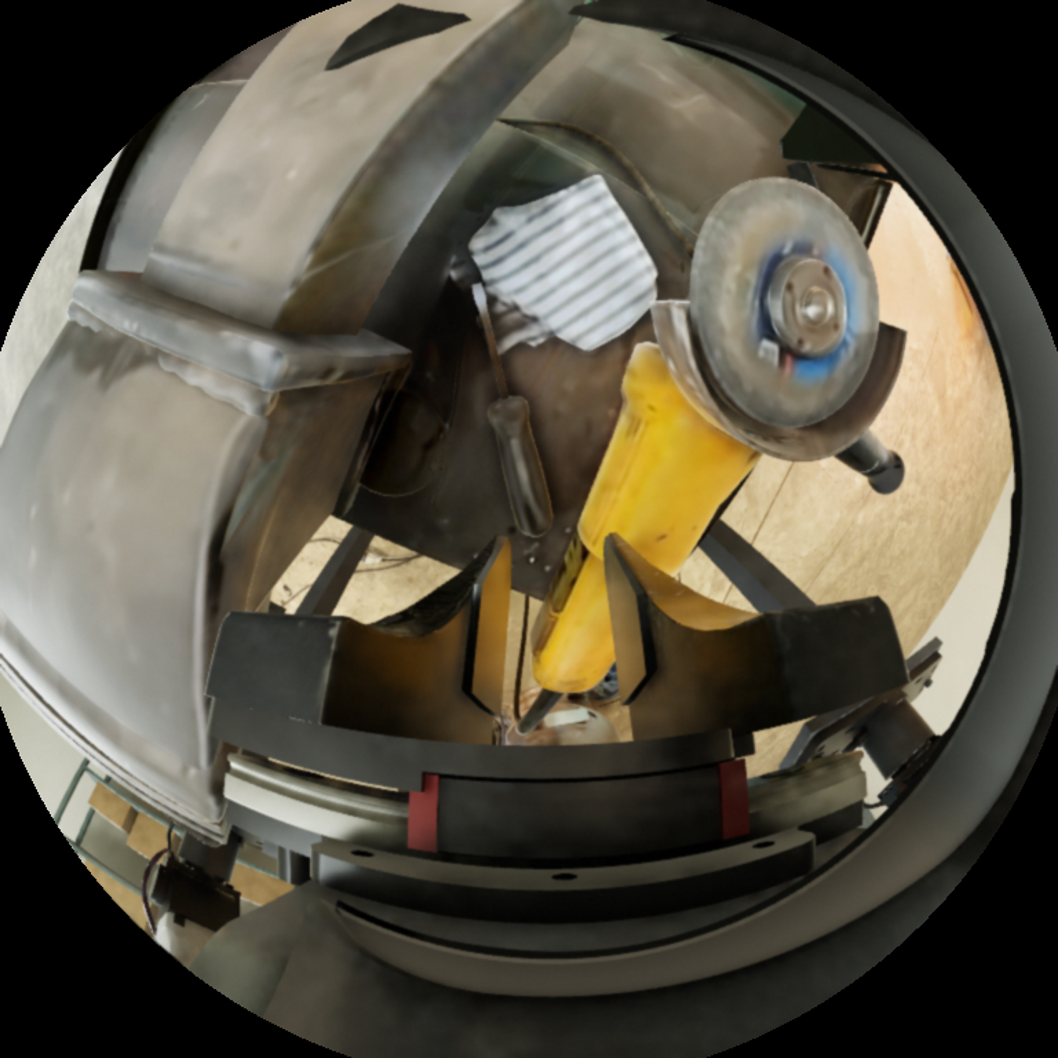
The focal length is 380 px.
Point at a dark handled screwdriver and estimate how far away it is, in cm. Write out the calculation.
Location: (535, 498)
Opposite edges: (487, 415), (527, 405)
Size in the image = sqrt((527 - 487)^2 + (415 - 405)^2) = 41 px
True size: about 2.0 cm
Depth = focal length * true size / size in the image = 380 * 2.0 / 41 = 18.5 cm
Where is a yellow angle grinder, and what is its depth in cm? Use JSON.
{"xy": [750, 347], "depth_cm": 10.7}
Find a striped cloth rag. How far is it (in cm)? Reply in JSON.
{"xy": [587, 252], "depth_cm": 15.2}
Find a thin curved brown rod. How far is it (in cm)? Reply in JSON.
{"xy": [661, 210], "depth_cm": 14.5}
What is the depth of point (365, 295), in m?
0.11
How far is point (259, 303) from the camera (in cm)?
6.6
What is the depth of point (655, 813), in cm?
2.6
